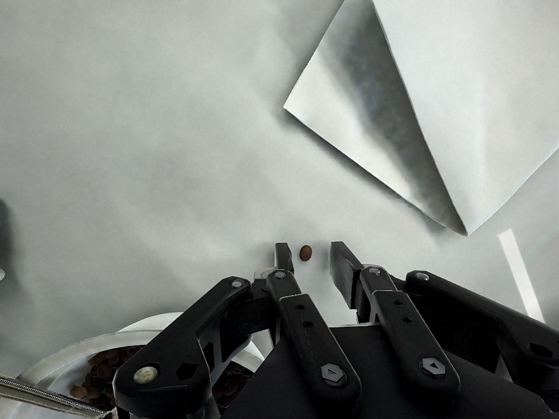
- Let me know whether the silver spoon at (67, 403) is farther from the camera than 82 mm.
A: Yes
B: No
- A: Yes
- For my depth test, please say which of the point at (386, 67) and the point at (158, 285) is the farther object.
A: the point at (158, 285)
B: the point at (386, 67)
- A: the point at (158, 285)
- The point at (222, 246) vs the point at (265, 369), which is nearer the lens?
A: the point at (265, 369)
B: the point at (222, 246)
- A: the point at (265, 369)
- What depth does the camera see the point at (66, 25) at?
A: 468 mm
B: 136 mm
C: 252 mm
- B: 136 mm
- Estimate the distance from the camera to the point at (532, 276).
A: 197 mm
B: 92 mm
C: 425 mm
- A: 197 mm
